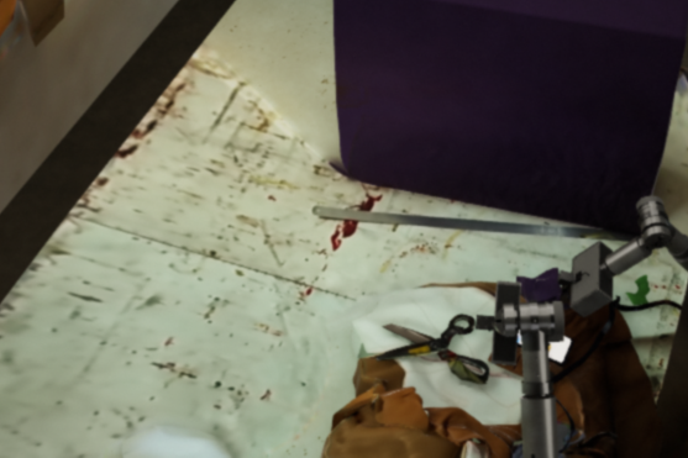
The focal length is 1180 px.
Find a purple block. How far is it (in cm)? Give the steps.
Location: (521, 96)
Endpoints: (334, 56), (672, 106)
Span in the image = sqrt((672 - 334)**2 + (106 - 56)**2) = 342 px
Physical span ~ 81.2 cm
Depth = focal length * physical span / span in the image = 1180 * 81.2 / 342 = 280.2 cm
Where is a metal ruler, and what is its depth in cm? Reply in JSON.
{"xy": [511, 227], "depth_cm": 305.5}
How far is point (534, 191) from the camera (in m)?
3.02
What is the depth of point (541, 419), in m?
1.97
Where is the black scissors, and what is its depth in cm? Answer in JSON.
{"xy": [424, 342], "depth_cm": 268.8}
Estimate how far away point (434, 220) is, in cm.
307.6
